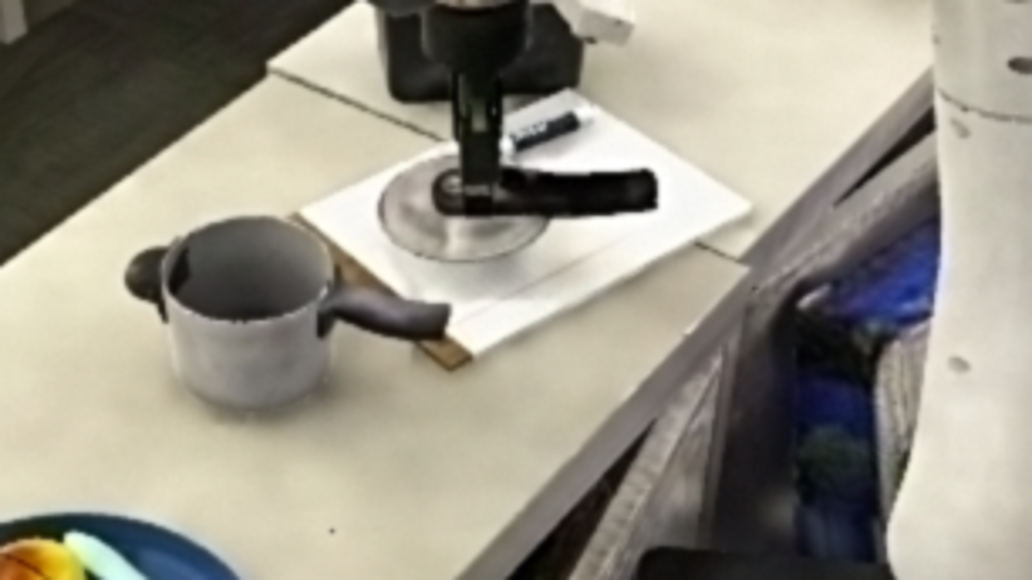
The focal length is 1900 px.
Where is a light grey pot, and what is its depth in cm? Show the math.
Pixel: (234, 291)
Edge pixels: (253, 215), (325, 380)
Apparent span = sqrt((325 - 253)^2 + (380 - 215)^2) = 180 px
Real span: about 12.8 cm
Distance from the camera = focal length * real span / apparent span = 1900 * 12.8 / 180 = 135.1 cm
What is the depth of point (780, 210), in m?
1.49
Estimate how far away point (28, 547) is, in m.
1.18
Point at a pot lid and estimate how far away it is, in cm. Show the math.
Pixel: (534, 197)
Edge pixels: (377, 209), (653, 209)
Apparent span = 653 - 377 = 276 px
Real span: about 20.4 cm
Distance from the camera = focal length * real span / apparent span = 1900 * 20.4 / 276 = 140.4 cm
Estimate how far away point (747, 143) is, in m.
1.55
